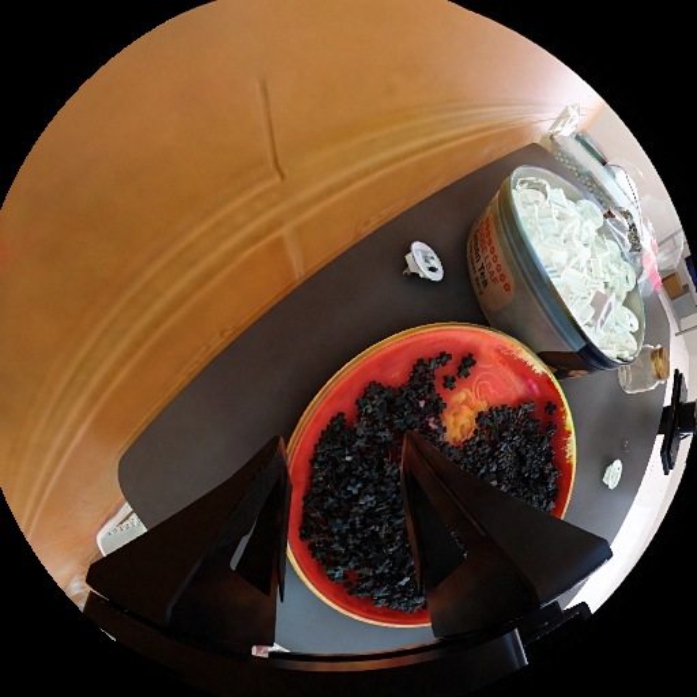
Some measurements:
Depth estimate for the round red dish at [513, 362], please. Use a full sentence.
From the lens, the round red dish at [513, 362] is about 6.5 inches away.
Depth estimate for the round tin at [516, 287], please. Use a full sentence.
From the lens, the round tin at [516, 287] is about 5.6 inches away.
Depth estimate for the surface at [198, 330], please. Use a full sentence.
From the lens, the surface at [198, 330] is about 5.4 inches away.
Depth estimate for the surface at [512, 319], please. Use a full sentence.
From the lens, the surface at [512, 319] is about 6.2 inches away.
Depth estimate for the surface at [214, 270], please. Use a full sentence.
From the lens, the surface at [214, 270] is about 4.3 inches away.
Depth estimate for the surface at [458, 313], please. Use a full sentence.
From the lens, the surface at [458, 313] is about 7.3 inches away.
